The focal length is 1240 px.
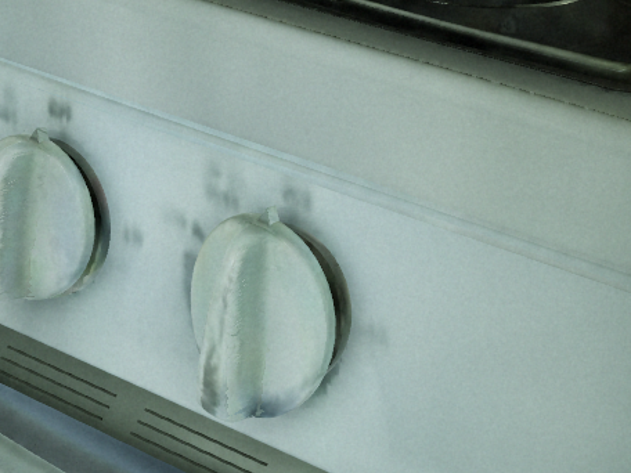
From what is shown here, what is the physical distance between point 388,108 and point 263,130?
0.042m

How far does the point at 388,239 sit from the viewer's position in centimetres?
34.3

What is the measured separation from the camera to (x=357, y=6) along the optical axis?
0.390m

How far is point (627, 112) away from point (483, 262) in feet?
0.193

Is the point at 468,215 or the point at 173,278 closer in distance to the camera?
the point at 468,215

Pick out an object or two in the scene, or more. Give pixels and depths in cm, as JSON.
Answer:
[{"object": "burner knob", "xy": [273, 356], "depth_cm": 35.3}]

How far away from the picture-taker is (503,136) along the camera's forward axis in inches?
12.42

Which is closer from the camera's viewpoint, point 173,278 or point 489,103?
point 489,103

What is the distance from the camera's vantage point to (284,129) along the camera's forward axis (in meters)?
0.352

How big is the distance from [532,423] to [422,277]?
0.162 feet

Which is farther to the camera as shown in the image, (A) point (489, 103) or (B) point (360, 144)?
(B) point (360, 144)

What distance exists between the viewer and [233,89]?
1.176ft

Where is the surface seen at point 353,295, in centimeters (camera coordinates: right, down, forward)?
(1.1, 1.7, 35.3)

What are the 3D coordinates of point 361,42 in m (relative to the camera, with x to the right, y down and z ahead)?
(0.014, -0.059, 0.374)

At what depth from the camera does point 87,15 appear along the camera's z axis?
1.254 feet

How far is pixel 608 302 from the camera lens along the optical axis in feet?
1.022

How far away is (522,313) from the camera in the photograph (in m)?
0.325

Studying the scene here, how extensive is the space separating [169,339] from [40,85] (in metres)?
0.090
